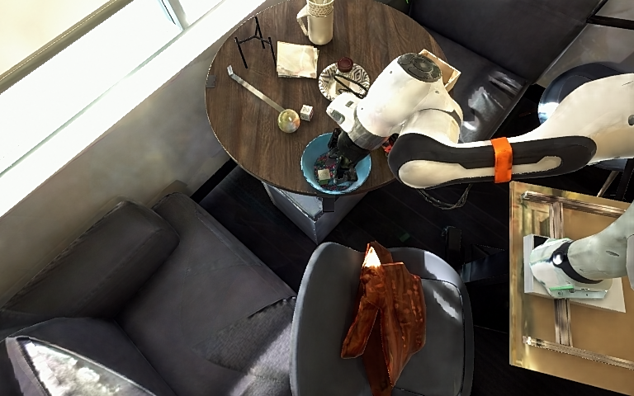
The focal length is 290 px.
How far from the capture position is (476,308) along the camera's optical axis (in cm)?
143.3

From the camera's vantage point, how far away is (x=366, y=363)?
1.21 meters

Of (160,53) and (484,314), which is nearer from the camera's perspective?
(160,53)

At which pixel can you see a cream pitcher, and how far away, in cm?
(324, 26), 89.8 cm

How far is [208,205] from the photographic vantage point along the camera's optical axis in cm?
188.4

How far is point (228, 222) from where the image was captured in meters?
1.84

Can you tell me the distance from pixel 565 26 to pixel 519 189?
3.195 ft

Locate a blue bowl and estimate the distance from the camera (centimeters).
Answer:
(365, 166), 75.0 centimeters

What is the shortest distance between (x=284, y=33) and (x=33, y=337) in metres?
1.35

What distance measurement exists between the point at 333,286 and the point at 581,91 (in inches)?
34.48

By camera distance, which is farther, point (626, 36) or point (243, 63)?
point (626, 36)

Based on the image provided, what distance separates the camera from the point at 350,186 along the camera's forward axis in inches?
30.43

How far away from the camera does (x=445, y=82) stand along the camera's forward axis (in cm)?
88.6

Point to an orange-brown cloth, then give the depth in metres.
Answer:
(391, 305), 1.131 metres

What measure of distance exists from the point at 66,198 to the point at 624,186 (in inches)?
81.73

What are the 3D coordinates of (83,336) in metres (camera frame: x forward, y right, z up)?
(1.105, -0.882, -0.523)

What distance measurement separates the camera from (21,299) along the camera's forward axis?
3.786 feet

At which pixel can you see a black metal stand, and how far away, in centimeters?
[239,48], 86.3 centimeters

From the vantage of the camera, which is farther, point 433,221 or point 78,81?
point 433,221

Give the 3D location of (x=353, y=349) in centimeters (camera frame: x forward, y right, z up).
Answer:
(107.5, 13.5, -55.8)

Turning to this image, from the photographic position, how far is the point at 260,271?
1391mm
